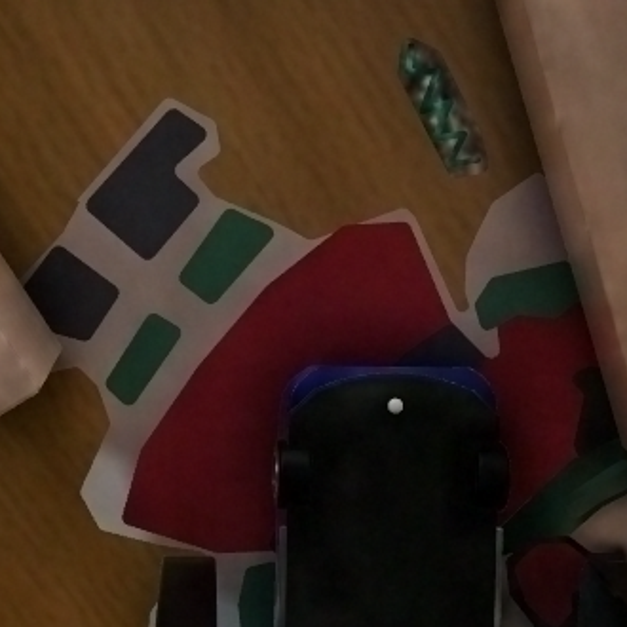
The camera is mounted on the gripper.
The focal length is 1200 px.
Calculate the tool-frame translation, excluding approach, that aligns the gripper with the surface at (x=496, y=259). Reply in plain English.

The alignment correction needed for the surface at (x=496, y=259) in the end effector's frame is 1.7 cm right and 4.7 cm up.

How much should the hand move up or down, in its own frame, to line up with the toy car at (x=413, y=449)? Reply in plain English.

The up/down offset of the toy car at (x=413, y=449) from the tool axis, in the gripper frame, is 2.2 cm up.

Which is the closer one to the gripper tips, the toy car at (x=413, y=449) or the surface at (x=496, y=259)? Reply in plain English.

Comparing distances from the fingertips to the toy car at (x=413, y=449) and to the surface at (x=496, y=259), the shorter one belongs to the toy car at (x=413, y=449).

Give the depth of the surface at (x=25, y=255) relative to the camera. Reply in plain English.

The distance between the lens and the surface at (x=25, y=255) is 17.4 cm.

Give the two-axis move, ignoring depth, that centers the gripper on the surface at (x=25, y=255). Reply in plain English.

In the wrist camera view, aligning the jaws with the surface at (x=25, y=255) takes a move of 5.1 cm left and 4.7 cm up.

